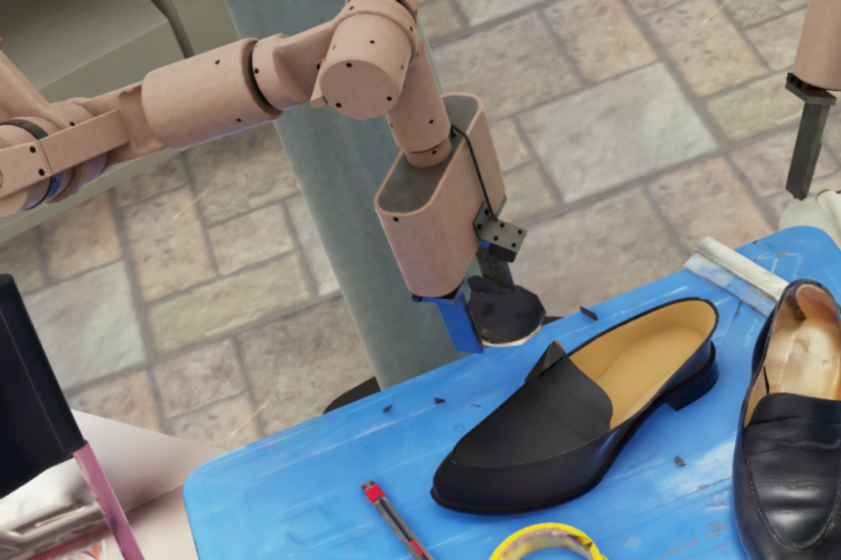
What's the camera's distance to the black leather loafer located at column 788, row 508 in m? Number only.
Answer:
1.47
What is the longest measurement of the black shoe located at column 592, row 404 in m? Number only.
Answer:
0.28
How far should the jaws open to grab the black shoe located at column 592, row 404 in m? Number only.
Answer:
0.11
